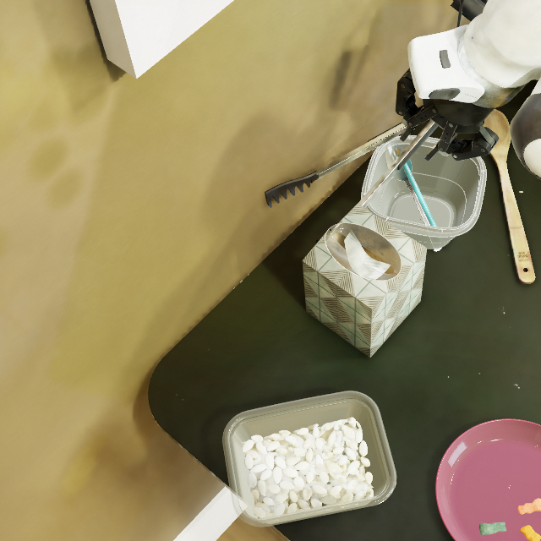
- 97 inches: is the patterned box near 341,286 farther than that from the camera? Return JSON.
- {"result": false}
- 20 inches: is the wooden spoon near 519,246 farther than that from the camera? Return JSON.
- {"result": true}
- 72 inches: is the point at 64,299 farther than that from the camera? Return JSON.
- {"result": false}
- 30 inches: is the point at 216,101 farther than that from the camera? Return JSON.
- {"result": true}
